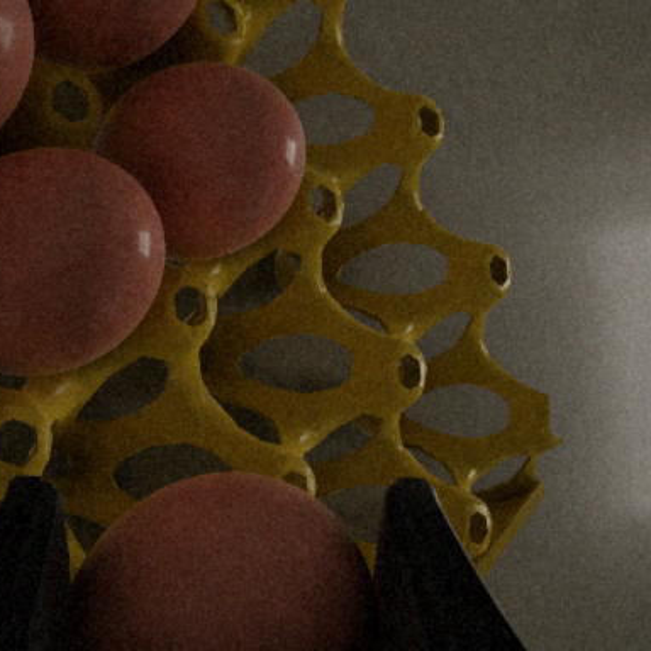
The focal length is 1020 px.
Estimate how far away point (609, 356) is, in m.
0.401
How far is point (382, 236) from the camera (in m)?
0.289
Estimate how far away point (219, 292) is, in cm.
24.8
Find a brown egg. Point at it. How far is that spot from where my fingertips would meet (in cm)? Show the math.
Where the fingertips would meet: at (221, 530), depth ≈ 13.3 cm
Brown egg: at (44, 226), depth ≈ 17.2 cm
Forward = object depth - fingertip depth = 17.2 - 13.3 = 3.9 cm
Right of the fingertips ≈ -3.0 cm
Down from the fingertips ≈ -4.3 cm
Total distance = √(forward² + right² + down²) = √(3.9² + (-3.0)² + (-4.3)²) = 6.5 cm
